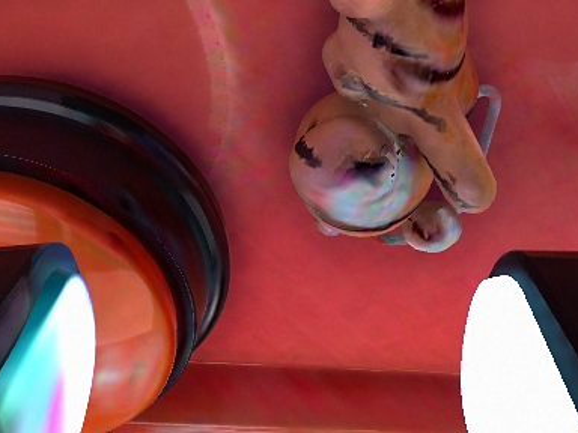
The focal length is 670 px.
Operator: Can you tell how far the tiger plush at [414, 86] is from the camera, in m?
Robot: 0.110
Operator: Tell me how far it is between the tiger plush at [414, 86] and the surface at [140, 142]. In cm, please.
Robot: 5.8
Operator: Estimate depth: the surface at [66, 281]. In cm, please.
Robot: 6.9
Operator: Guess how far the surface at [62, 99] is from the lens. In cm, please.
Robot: 13.3
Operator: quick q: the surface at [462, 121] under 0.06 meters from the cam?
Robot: No.
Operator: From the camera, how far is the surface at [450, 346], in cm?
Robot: 18.1
